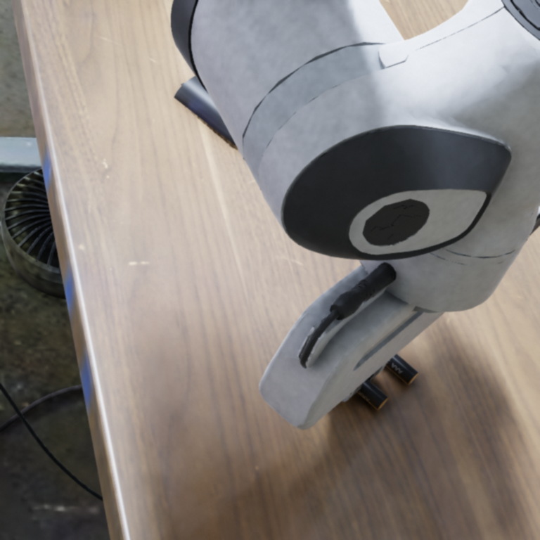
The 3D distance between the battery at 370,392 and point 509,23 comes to 294 millimetres.
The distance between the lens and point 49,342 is 1968 millimetres.
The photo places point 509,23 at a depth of 665 millimetres.
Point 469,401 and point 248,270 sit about 162 millimetres from each other.
